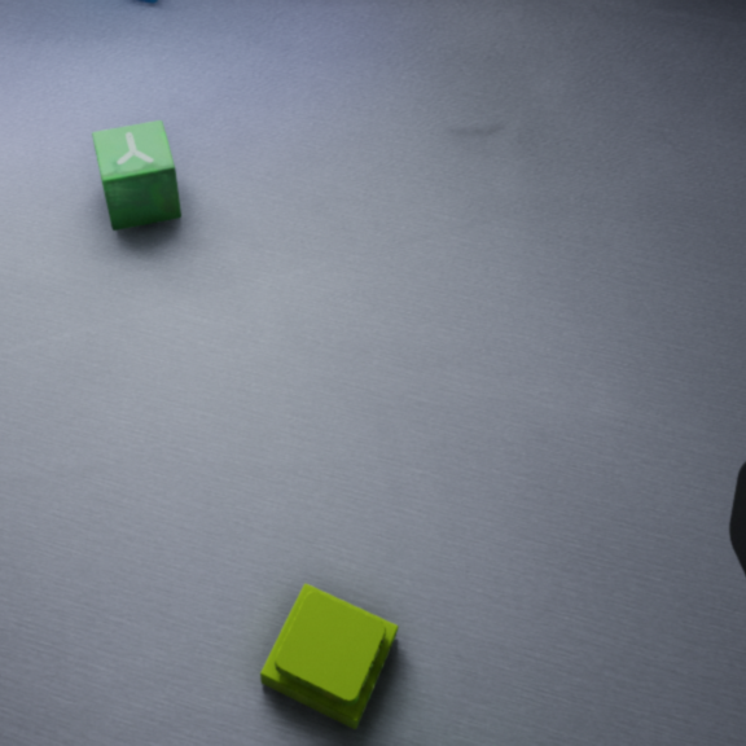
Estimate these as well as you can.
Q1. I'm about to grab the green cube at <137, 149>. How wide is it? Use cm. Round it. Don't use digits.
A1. Three centimetres

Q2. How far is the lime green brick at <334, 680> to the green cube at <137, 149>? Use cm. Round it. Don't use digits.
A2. Twenty-two centimetres

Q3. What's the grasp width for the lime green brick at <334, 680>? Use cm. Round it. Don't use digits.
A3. Three centimetres

